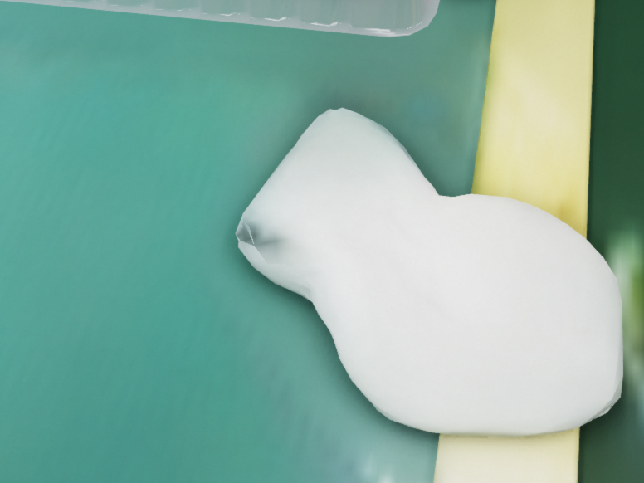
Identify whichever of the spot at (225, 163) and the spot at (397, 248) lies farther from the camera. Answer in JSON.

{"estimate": "spot at (225, 163)"}

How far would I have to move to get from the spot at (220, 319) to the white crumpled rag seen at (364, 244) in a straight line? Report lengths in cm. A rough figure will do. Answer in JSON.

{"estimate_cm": 4}

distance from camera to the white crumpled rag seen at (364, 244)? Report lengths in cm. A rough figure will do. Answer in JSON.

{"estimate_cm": 23}

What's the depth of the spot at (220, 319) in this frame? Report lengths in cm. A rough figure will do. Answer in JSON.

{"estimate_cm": 24}

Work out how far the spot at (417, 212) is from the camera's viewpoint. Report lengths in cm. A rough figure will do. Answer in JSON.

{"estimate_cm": 24}

